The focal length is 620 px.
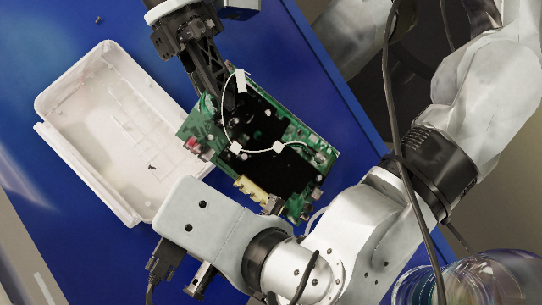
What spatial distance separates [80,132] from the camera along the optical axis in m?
0.688

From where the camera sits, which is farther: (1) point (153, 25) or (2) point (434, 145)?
(1) point (153, 25)

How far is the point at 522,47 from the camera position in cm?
42.9

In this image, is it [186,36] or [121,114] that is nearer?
[186,36]

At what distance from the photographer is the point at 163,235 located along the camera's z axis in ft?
1.434

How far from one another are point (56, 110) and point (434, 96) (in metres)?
0.421

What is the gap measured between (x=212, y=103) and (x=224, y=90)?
20 millimetres

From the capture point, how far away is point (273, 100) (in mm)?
649

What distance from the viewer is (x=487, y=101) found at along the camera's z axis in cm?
42.1

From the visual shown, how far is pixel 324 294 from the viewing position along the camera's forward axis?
0.403 m

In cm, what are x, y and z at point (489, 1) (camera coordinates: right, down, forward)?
(15.6, -10.8, 44.4)

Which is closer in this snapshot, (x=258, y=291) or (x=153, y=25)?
(x=258, y=291)

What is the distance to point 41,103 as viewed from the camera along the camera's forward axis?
681 mm

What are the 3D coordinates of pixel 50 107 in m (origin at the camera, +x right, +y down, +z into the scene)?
(-0.246, -0.051, 0.692)

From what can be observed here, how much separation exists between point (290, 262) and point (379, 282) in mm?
63

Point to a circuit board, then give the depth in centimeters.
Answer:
(298,174), 64.9 centimeters

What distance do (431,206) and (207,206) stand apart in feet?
0.513

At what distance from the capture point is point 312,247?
16.94 inches
